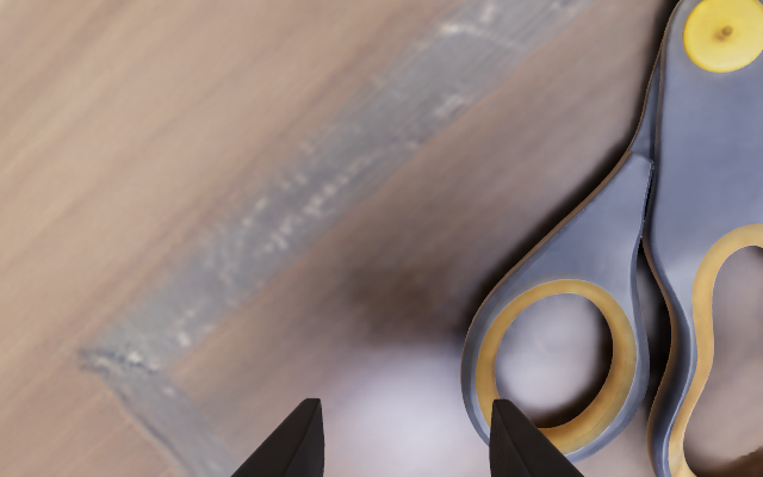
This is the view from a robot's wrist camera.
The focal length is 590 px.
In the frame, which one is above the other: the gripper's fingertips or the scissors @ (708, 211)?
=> The scissors @ (708, 211).
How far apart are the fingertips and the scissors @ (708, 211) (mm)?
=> 77 mm.
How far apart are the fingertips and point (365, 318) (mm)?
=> 47 mm.
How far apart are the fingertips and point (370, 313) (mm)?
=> 47 mm.
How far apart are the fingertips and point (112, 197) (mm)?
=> 105 mm.
